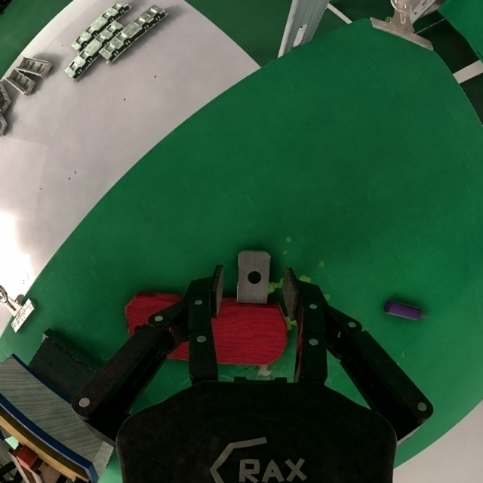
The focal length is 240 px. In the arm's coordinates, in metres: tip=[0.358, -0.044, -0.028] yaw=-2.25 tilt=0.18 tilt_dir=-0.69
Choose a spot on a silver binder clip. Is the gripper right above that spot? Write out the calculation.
Silver binder clip: pixel (398, 24)
Spot straight below the gripper: (253, 270)
Offset right in the image ≈ 0.138 m
Offset up in the image ≈ 0.248 m
Image right, in the arm's axes = (cos(yaw), sin(yaw)) = (cos(-2.25), sin(-2.25)) = (-0.628, -0.778)
Image up, in the arm's axes = (-sin(yaw), cos(yaw)) = (0.778, -0.628)
Move = offset right * image right + offset up * image up = 0.138 * (-0.628, -0.778) + 0.248 * (0.778, -0.628) = (0.106, -0.263) m
Target = tip + move = (0.358, -0.044) + (0.106, -0.263) = (0.464, -0.307) m
Distance to move = sqrt(0.106^2 + (-0.263)^2) = 0.284 m
Lined up (within 0.02 m)? 0.284 >= 0.02, so no
